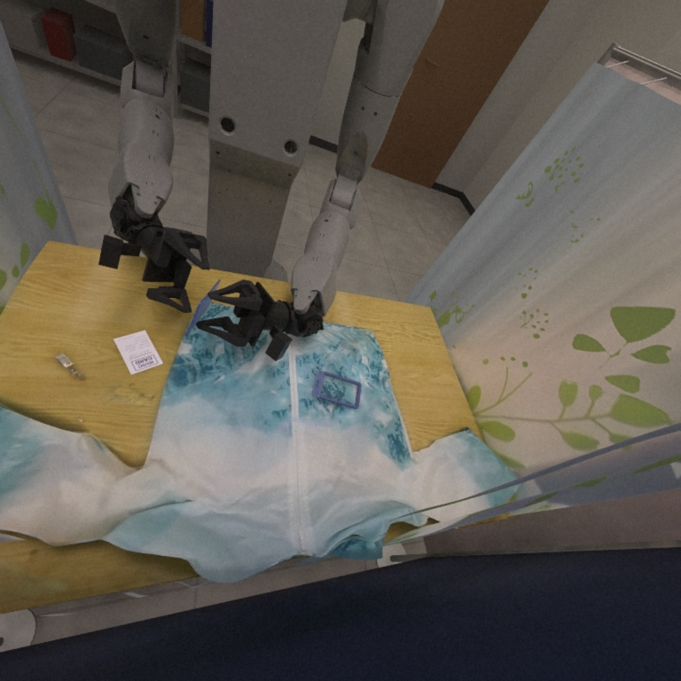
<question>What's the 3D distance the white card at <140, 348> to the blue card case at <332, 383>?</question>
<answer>About 39.3 centimeters</answer>
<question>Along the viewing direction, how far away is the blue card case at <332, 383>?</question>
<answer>About 68.5 centimeters</answer>
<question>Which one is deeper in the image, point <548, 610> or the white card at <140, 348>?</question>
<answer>The white card at <140, 348></answer>
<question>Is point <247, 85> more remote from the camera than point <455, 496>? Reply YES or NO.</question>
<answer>NO</answer>
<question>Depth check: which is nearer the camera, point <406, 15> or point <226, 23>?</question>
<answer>Point <226, 23></answer>
